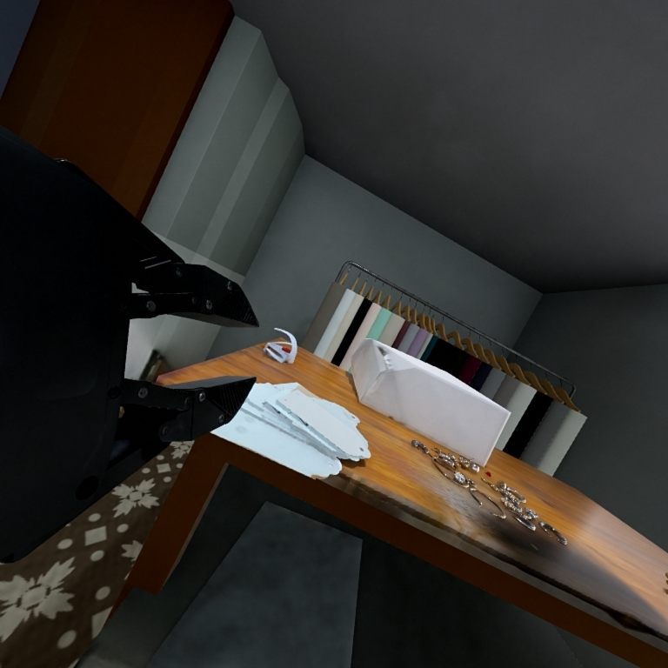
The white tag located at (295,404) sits 11.1 inches from the camera.
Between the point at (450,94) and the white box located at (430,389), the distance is 65.5 inches.
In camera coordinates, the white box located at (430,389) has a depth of 19.2 inches.
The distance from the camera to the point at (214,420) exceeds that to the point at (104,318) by 2.8 inches.
